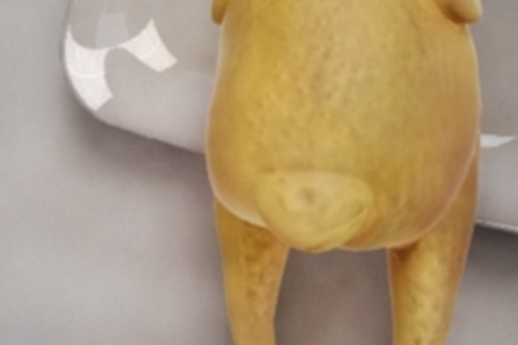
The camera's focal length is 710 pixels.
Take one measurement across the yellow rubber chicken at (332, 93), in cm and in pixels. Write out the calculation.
Physical size ~ 8.0 cm
Edges: (212, 92), (480, 95)
Size in the image = sqrt((480 - 212)**2 + (95 - 92)**2) = 268 px
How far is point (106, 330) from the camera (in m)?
0.303
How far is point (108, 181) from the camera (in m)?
0.308
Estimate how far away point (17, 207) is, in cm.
31.9
